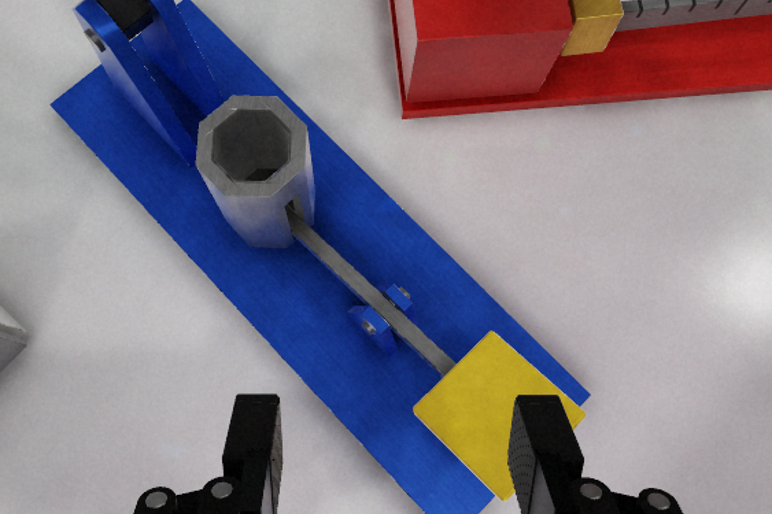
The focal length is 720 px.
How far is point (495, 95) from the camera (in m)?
0.308
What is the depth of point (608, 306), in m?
0.294
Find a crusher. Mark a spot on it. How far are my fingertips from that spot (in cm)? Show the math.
Where the fingertips would meet: pixel (395, 429), depth ~ 14.5 cm
Crusher: pixel (202, 156), depth ~ 23.0 cm
Forward = object depth - fingertip depth = 23.0 - 14.5 = 8.5 cm
Right of the fingertips ~ -5.7 cm
Down from the fingertips ~ -6.6 cm
Total distance = sqrt(forward**2 + right**2 + down**2) = sqrt(8.5**2 + (-5.7)**2 + (-6.6)**2) = 12.2 cm
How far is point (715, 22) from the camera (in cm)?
31.8
